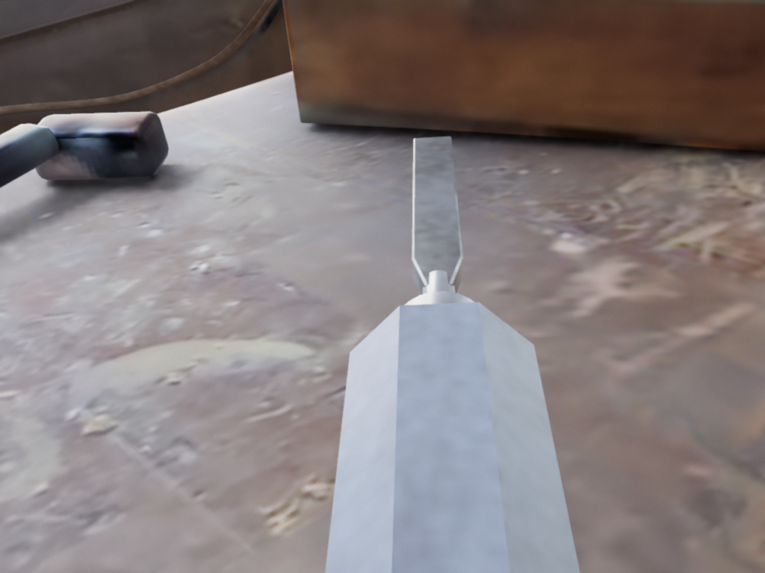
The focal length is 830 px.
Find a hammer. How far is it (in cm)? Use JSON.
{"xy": [66, 157], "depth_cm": 38.9}
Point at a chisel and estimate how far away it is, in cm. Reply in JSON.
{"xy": [477, 470], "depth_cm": 9.7}
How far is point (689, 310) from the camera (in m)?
0.262
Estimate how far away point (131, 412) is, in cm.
24.2
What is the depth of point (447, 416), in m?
0.105
